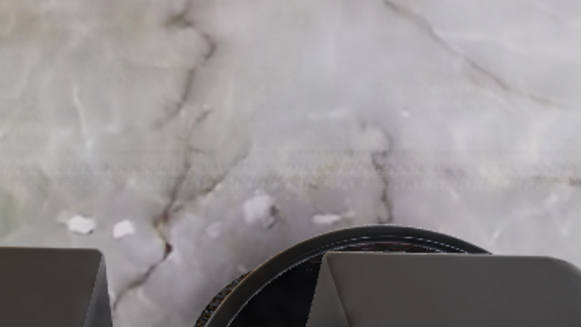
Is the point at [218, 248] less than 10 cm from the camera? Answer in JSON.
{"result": false}

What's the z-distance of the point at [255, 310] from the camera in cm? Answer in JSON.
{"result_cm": 23.5}

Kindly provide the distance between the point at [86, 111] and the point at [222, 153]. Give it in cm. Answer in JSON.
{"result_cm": 5.4}

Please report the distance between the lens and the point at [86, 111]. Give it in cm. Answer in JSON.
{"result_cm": 25.2}

